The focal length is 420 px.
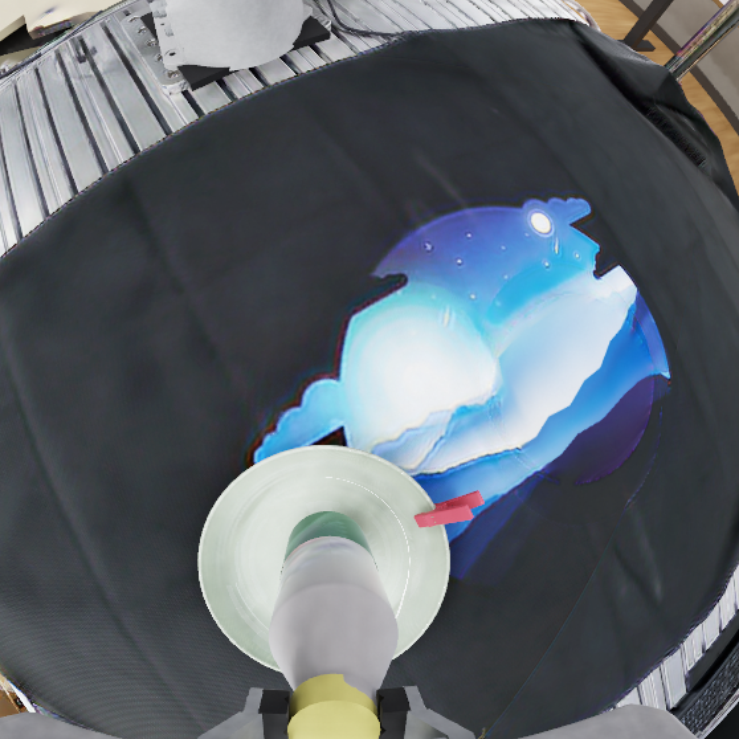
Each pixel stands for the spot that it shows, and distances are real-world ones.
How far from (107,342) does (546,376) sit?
0.40m

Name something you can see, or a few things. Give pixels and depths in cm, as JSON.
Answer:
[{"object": "red clamp", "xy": [441, 515], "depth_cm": 29.2}, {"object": "water bottle", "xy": [319, 657], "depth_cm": 12.8}, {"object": "black keyboard", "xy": [686, 706], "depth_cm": 32.1}]

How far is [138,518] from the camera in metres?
0.30

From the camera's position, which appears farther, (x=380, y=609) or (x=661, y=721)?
(x=380, y=609)

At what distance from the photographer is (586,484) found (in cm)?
35.7

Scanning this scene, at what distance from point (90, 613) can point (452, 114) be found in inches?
24.94

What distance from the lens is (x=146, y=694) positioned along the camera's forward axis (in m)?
0.28

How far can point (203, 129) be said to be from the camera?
36.3cm

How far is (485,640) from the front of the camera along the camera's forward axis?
0.32 metres

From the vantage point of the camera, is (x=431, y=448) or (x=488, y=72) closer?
(x=431, y=448)

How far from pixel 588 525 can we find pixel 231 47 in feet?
1.96

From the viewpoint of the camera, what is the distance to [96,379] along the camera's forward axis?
0.32 m

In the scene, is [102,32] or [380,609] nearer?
[380,609]

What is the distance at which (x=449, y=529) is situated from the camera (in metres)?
0.34

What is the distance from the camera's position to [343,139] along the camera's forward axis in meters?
0.38

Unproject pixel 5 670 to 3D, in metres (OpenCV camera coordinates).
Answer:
(-0.402, 0.334, 0.246)

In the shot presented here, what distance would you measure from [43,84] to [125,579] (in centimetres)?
64.3

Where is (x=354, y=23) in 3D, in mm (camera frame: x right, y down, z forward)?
(-3, -450, 413)
